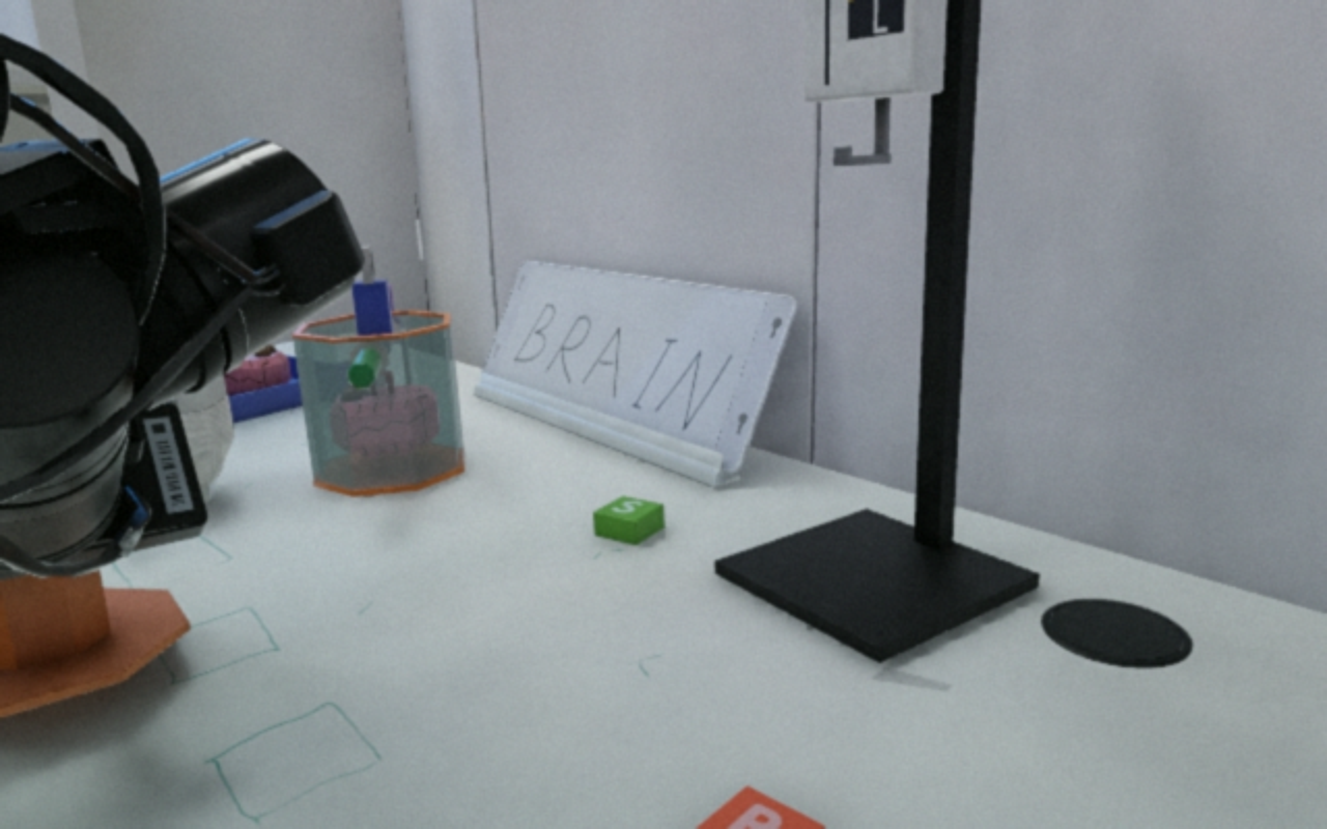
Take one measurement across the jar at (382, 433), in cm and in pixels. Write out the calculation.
Actual size ≈ 10.2 cm
Edge pixels: (372, 336), (388, 492)
Apparent size = √((388 - 372)² + (492 - 336)²) = 157 px
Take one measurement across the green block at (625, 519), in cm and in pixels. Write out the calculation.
Actual size ≈ 4.2 cm
Edge pixels: (593, 513), (665, 527)
Apparent size = √((665 - 593)² + (527 - 513)²) = 73 px
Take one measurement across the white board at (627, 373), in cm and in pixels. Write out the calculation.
Actual size ≈ 13.5 cm
Edge pixels: (603, 445), (660, 277)
Apparent size = √((660 - 603)² + (445 - 277)²) = 177 px
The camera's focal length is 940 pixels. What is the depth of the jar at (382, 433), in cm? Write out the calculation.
Distance = focal length × actual size / apparent size = 940 × 10.2 / 157 = 61.1 cm
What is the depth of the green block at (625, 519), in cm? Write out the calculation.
Distance = focal length × actual size / apparent size = 940 × 4.2 / 73 = 54.1 cm
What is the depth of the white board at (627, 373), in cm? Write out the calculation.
Distance = focal length × actual size / apparent size = 940 × 13.5 / 177 = 71.7 cm
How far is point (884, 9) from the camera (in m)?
0.366
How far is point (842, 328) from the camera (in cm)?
60.0
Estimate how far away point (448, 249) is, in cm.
111.6
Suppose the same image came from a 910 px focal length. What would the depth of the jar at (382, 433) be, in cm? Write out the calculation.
Distance = focal length × actual size / apparent size = 910 × 10.2 / 157 = 59.1 cm
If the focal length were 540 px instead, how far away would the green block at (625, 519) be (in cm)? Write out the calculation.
Distance = focal length × actual size / apparent size = 540 × 4.2 / 73 = 31.1 cm
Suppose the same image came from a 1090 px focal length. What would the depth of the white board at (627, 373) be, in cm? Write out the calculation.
Distance = focal length × actual size / apparent size = 1090 × 13.5 / 177 = 83.1 cm
